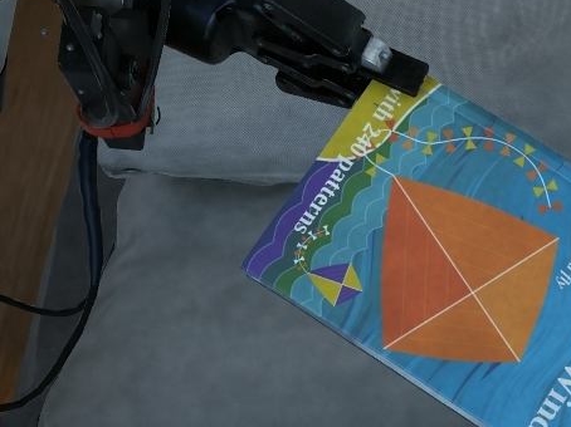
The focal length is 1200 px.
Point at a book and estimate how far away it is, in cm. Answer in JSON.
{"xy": [364, 237], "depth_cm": 69.1}
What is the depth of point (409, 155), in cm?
70.7
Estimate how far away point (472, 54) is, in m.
1.02
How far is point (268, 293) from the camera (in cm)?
103.1
